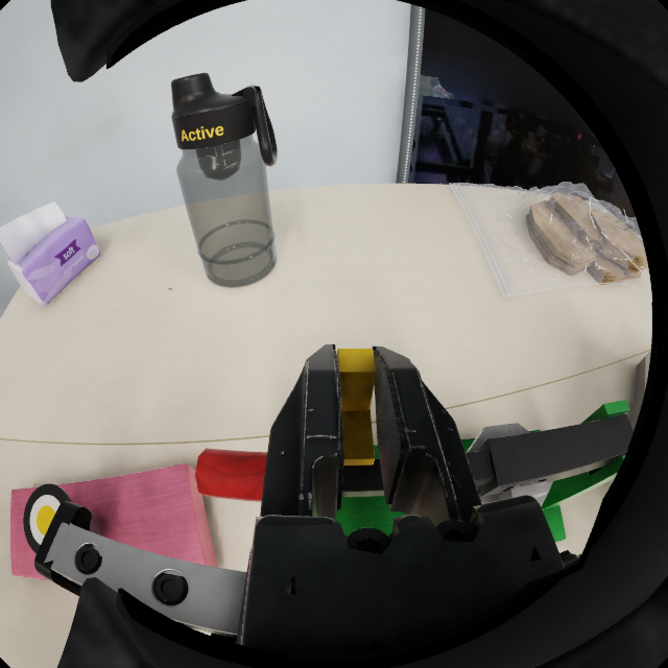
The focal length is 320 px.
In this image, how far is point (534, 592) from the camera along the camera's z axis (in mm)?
10

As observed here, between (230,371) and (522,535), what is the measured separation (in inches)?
9.51

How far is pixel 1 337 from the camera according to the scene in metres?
0.264

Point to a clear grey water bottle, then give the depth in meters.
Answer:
(220, 214), 0.244 meters

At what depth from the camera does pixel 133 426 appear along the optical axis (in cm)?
20.8

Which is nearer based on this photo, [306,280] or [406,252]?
[306,280]

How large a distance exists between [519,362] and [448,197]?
1.053ft

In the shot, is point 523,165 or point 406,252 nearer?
point 406,252

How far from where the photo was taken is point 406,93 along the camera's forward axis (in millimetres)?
398

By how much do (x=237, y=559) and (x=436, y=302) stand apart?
0.887 feet

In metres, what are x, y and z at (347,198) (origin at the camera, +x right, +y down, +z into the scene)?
(0.019, -0.198, 0.440)

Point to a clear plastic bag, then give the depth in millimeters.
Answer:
(510, 234), 364 millimeters

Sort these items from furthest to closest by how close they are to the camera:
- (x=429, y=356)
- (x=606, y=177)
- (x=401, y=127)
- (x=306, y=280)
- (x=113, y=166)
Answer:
(x=606, y=177)
(x=113, y=166)
(x=401, y=127)
(x=306, y=280)
(x=429, y=356)

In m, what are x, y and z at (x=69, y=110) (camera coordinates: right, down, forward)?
(-0.615, -0.521, 0.429)

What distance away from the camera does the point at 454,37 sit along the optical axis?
0.326m

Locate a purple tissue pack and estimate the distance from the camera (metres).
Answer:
(49, 259), 0.282 metres

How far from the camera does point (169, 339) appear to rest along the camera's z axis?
0.870ft

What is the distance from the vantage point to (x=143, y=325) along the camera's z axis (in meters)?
0.277

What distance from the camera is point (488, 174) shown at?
1.790ft

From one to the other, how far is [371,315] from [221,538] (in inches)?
8.42
